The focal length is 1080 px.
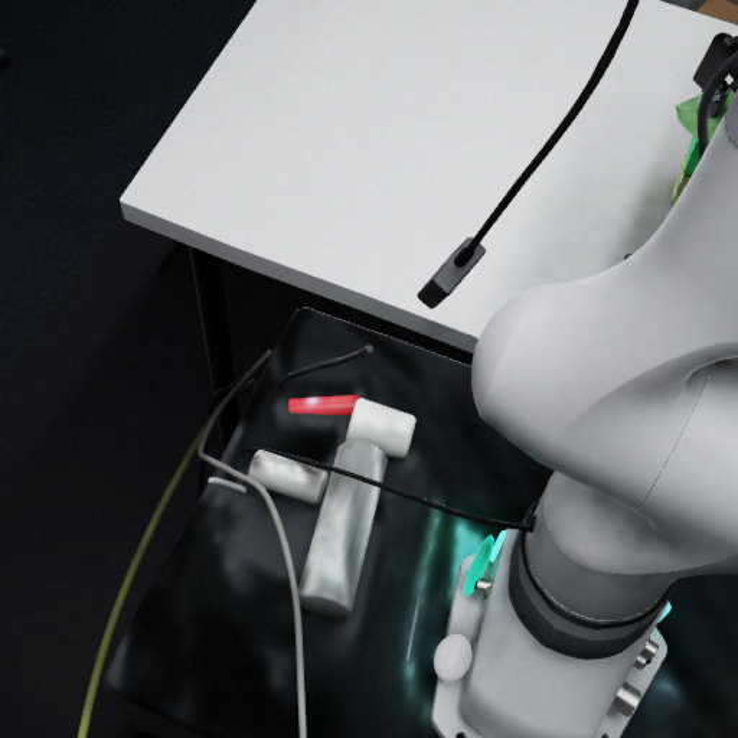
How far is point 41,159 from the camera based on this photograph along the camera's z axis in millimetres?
2217

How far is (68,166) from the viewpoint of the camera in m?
2.21

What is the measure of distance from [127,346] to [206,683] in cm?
117.2

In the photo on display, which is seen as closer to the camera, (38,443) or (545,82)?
(545,82)

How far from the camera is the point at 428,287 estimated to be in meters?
0.79

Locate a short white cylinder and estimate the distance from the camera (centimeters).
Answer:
[389, 427], 100.0 centimeters

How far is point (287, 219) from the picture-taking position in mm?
1231

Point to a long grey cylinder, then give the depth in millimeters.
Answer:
(335, 557), 929 millimeters

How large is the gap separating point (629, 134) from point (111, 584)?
1076mm

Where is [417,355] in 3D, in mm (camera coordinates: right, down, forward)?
(48, -14, 1078)

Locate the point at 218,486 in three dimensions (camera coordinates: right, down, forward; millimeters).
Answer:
(-139, 108, 997)

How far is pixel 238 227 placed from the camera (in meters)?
1.22

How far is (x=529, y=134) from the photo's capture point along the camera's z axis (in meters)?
1.31

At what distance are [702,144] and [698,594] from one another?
52.3 centimetres

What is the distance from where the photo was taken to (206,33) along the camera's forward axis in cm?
242.0

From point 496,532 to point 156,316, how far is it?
1.19 meters

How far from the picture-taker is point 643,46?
1399mm

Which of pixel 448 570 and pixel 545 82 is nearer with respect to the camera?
pixel 448 570

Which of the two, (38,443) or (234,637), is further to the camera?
(38,443)
